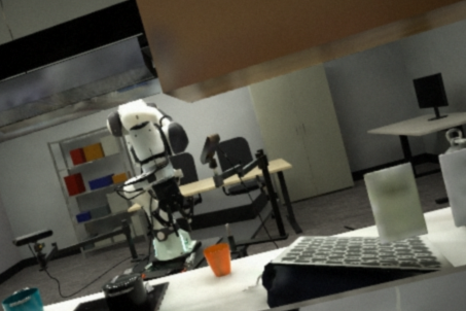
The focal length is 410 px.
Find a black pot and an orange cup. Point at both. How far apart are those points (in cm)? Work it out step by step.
Black pot: at (134, 303), depth: about 110.1 cm
Orange cup: at (222, 263), depth: about 118.6 cm
Gap across the image: about 25.9 cm
Depth gap = 118.6 - 110.1 = 8.5 cm
Straight-line distance = sqrt(gap across the image^2 + depth gap^2) = sqrt(25.9^2 + 8.5^2) = 27.3 cm
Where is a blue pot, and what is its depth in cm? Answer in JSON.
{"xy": [22, 306], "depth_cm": 126.7}
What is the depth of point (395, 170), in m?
0.63
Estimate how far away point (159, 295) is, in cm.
118.5
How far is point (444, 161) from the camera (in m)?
0.62
